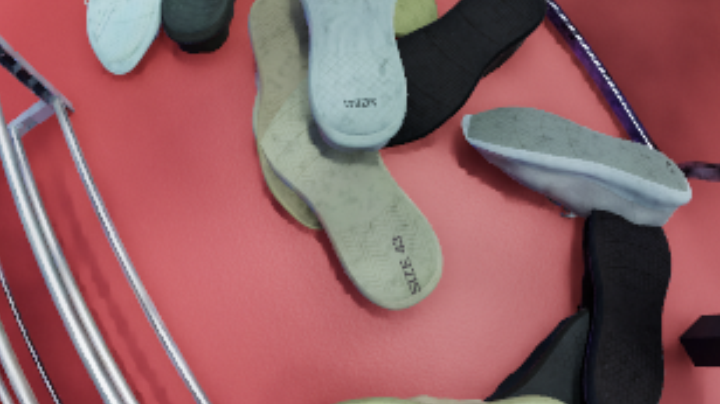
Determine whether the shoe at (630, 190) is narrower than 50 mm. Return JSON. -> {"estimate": false}
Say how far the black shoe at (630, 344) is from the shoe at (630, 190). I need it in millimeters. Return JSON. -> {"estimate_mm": 155}
